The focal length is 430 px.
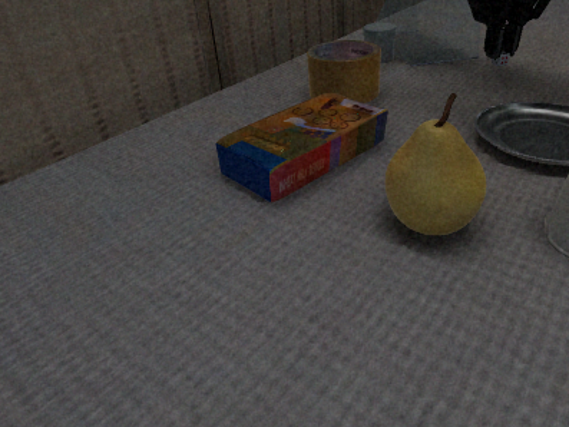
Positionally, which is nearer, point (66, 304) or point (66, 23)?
point (66, 304)

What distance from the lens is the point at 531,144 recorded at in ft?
1.344

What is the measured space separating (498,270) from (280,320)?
149 mm

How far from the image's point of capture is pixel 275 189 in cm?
36.1

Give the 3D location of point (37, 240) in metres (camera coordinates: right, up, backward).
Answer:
(-0.195, -0.020, -0.357)

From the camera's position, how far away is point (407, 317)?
0.259m

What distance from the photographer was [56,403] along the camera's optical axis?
0.239 m

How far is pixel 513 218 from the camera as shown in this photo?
1.060 feet

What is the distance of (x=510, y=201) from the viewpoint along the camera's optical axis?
341 millimetres

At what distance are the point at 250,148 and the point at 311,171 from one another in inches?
2.28

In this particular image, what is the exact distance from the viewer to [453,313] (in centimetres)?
25.8

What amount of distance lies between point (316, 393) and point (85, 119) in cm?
45.8

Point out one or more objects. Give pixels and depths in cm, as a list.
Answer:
- silver plate (542, 122): 44.3 cm
- yellow pear (429, 178): 27.7 cm

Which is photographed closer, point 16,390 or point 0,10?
point 16,390

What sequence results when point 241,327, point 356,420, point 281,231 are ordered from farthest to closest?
1. point 281,231
2. point 241,327
3. point 356,420

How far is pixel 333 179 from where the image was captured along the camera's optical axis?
391 millimetres

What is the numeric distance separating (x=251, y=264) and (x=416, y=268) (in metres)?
0.115

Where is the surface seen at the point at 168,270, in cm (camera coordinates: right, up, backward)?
(-8.1, -4.0, -31.4)
